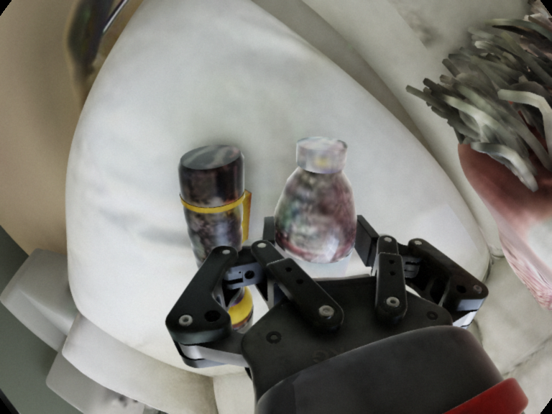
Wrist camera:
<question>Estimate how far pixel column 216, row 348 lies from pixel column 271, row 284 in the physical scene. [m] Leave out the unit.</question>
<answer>0.04</answer>
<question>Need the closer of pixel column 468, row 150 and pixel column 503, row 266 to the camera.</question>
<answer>pixel column 468, row 150</answer>
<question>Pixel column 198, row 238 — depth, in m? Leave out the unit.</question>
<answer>0.16</answer>
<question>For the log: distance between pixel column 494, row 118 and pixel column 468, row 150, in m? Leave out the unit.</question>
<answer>0.03</answer>
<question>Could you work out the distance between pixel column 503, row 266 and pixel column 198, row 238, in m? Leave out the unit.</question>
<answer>0.50</answer>
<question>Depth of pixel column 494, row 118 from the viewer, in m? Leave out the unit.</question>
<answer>0.06</answer>
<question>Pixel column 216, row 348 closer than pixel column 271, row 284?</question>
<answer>yes</answer>
